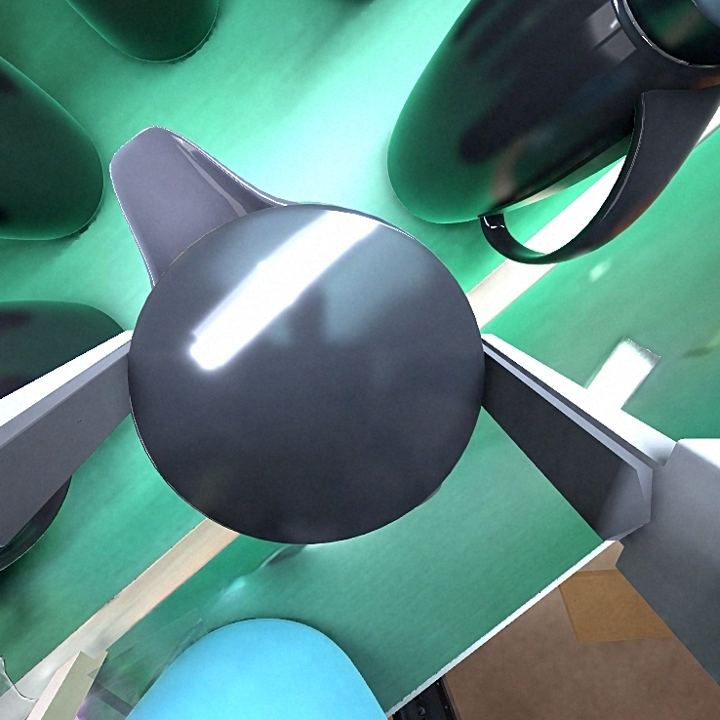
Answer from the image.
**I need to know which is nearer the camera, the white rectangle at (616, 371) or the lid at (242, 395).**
The lid.

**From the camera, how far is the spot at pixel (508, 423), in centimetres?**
6.8 cm.

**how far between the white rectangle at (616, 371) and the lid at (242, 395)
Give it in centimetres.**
44.5 cm.

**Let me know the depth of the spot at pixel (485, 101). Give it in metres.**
0.147 m.

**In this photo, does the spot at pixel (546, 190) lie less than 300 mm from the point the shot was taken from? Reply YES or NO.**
YES.

